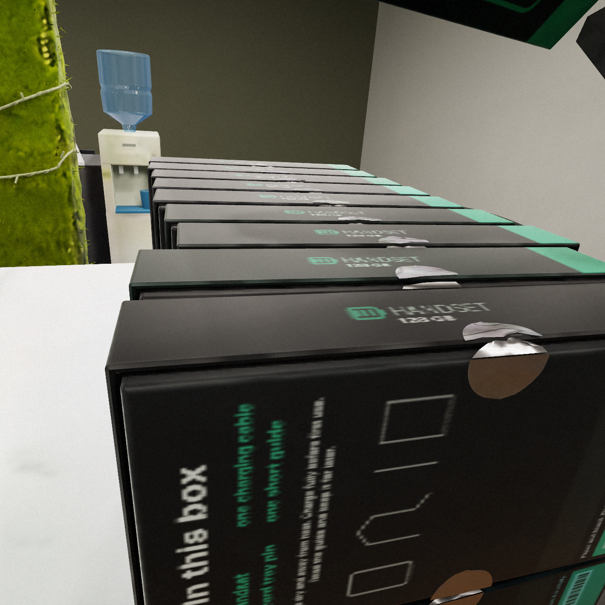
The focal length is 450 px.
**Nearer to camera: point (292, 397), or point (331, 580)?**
Point (292, 397).

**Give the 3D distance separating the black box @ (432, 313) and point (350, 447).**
47 mm.

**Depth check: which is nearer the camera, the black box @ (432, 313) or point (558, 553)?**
The black box @ (432, 313).

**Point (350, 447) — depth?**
120 mm.

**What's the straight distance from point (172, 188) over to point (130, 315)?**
194 mm.

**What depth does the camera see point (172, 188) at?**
293 mm.

